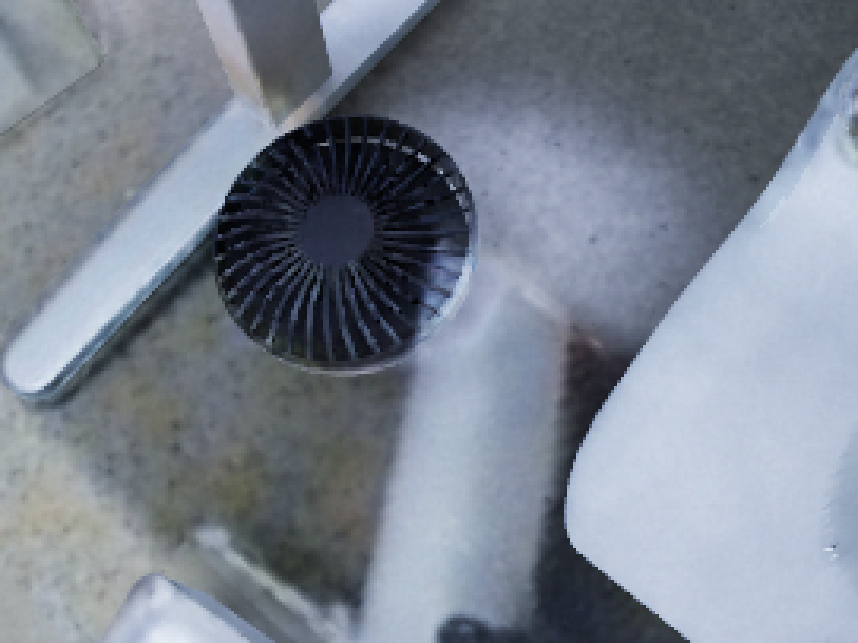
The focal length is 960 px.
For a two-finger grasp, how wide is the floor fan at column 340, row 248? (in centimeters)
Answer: 20.5 centimetres
